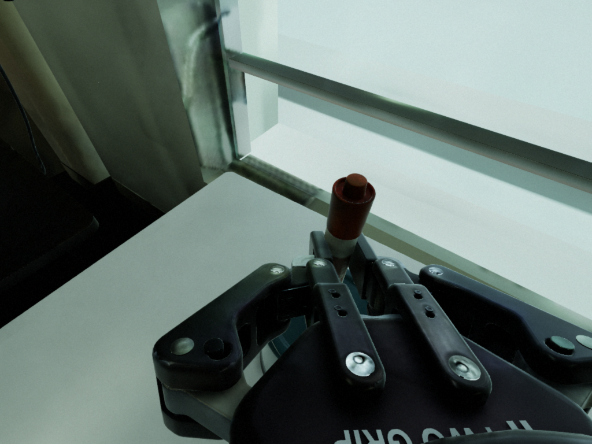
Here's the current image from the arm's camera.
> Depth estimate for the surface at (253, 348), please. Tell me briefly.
The surface at (253, 348) is at a depth of 10.5cm.
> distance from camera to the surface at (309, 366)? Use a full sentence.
The distance from the camera to the surface at (309, 366) is 7.5cm.
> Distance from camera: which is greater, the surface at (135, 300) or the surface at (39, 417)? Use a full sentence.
Of the surface at (135, 300) and the surface at (39, 417), the more distant from the viewpoint is the surface at (135, 300).
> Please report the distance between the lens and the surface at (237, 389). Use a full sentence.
Relative to the camera, the surface at (237, 389) sits at a depth of 7.5cm.
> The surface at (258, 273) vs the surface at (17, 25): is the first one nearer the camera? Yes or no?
yes
